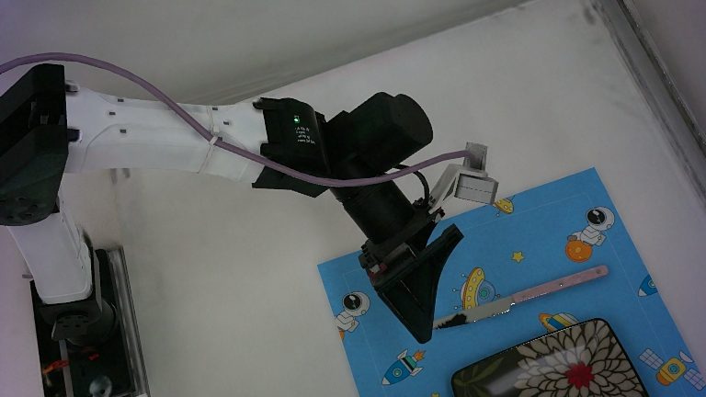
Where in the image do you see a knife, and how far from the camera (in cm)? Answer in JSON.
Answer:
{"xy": [570, 282], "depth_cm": 109.3}

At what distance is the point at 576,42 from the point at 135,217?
0.636 meters

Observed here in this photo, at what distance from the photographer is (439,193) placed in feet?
3.057

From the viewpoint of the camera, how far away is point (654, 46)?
4.100 feet

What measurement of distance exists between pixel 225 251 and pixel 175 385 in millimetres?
181

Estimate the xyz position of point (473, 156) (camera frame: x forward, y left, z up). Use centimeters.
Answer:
(93.9, -12.2, 4.2)

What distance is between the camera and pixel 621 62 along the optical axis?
124.6cm

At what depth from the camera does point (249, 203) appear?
4.015 ft

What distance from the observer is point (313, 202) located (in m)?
1.209

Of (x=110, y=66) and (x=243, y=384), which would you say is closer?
(x=110, y=66)

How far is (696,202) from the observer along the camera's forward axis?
3.685 ft

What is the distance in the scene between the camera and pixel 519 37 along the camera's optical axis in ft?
4.187

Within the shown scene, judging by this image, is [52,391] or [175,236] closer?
[52,391]

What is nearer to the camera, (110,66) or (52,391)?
(110,66)

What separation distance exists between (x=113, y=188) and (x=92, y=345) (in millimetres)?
237

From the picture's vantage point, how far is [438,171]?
47.25 inches

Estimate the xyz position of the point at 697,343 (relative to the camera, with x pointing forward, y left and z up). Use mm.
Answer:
(1045, -386, -162)
